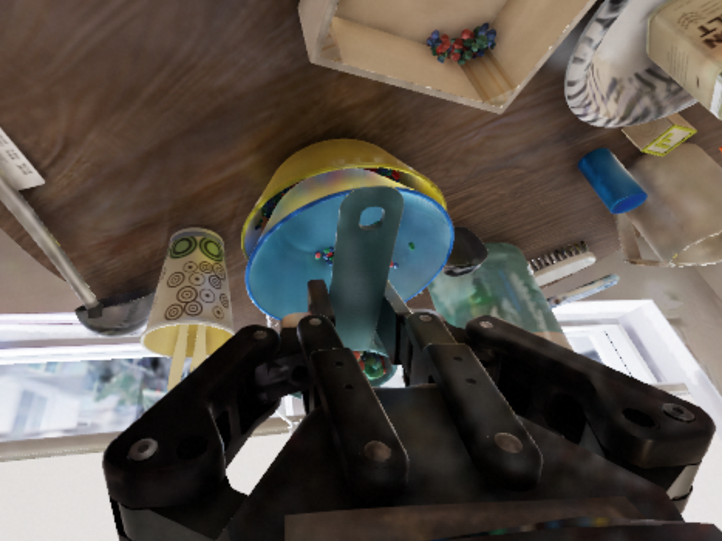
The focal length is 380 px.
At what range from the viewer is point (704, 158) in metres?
0.399

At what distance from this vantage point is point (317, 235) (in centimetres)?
36.6

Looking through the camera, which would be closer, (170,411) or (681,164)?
(170,411)

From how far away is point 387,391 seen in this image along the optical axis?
101mm

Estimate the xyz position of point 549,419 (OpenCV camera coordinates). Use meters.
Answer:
(0.052, 0.042, 0.122)

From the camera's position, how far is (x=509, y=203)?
44.8 centimetres

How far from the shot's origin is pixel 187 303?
0.316m

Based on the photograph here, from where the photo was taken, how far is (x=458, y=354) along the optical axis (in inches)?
4.20

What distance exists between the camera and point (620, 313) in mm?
1550

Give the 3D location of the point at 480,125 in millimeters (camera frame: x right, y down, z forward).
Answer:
(98, -127, 339)

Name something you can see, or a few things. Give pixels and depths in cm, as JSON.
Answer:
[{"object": "patterned paper cup", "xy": [197, 269], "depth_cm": 34.0}, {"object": "red capped spice bottle", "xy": [721, 67], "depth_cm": 24.6}, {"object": "cream container", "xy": [694, 190], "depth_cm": 38.4}]

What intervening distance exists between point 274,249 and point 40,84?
0.691 feet

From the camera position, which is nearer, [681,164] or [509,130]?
[509,130]

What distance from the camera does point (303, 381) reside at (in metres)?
0.124

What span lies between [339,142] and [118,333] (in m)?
0.316

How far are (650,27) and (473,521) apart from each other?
34.6 cm

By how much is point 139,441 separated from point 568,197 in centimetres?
48.8

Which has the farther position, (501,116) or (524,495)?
(501,116)
